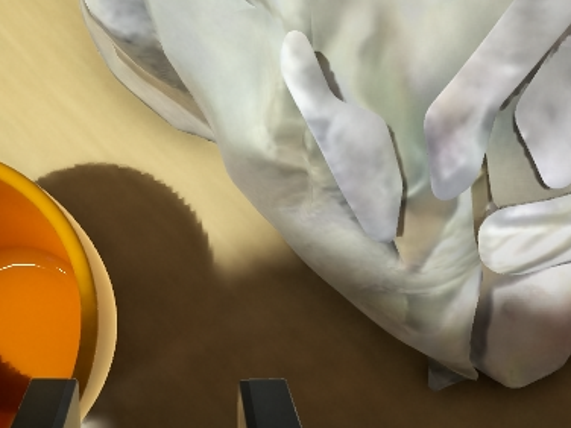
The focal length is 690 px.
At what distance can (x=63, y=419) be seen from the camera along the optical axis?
86 mm

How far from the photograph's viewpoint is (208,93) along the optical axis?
0.571 feet

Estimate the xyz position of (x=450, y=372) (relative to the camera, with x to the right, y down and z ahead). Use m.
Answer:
(0.051, 0.050, 0.229)

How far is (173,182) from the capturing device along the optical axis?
0.832ft

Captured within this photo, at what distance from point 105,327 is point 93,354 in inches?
0.48

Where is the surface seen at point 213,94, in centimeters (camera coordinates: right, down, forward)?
(-1.8, -3.0, 17.2)

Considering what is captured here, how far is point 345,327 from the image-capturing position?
0.247 metres

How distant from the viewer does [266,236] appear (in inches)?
9.91

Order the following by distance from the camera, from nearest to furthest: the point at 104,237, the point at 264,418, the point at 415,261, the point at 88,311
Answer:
the point at 264,418 → the point at 88,311 → the point at 415,261 → the point at 104,237

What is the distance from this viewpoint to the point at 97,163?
0.253 metres

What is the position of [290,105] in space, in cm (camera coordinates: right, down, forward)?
(0.1, -2.3, 15.0)

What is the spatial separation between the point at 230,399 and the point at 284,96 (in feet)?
0.425

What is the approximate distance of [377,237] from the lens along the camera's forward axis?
150 millimetres

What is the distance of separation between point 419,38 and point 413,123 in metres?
0.020

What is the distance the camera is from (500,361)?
23.5cm

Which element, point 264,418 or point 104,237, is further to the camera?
point 104,237

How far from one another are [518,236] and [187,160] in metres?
0.123

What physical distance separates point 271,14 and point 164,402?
0.487ft

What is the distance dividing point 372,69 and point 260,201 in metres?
0.059

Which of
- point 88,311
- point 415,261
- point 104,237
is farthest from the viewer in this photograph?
point 104,237

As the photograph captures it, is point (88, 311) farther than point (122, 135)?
No

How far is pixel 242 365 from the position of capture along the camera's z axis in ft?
0.795

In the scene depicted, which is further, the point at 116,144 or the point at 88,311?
the point at 116,144
